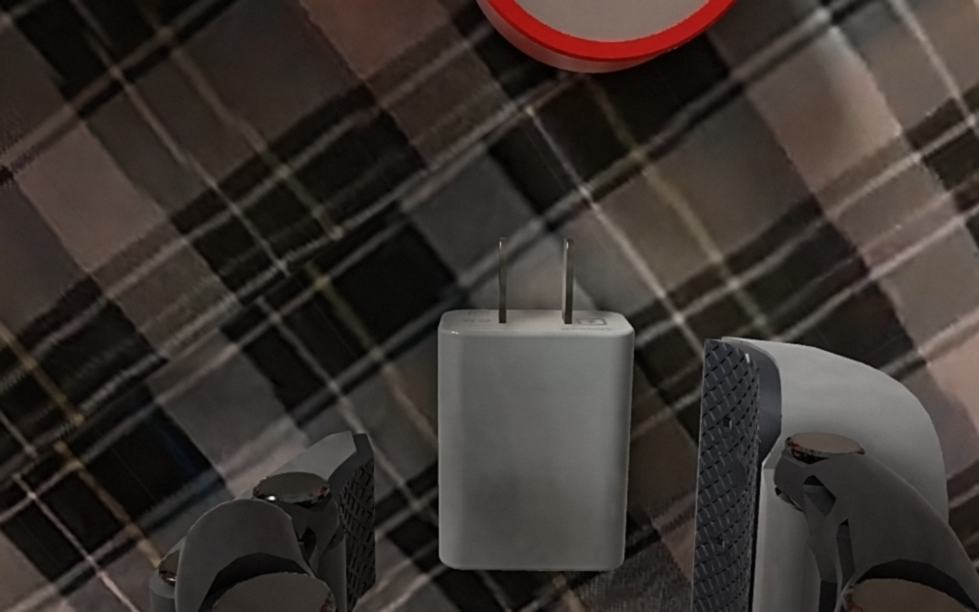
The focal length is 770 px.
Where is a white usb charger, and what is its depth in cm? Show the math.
Pixel: (547, 374)
Endpoints: (437, 402), (630, 405)
Span in pixels = √((630 - 437)² + (405 - 402)²) = 193 px
Physical span ≈ 3.6 cm
Depth = focal length × physical span / span in pixels = 770 × 3.6 / 193 = 14.4 cm
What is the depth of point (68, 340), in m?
0.16
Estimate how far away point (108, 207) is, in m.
0.16
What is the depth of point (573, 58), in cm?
12.9
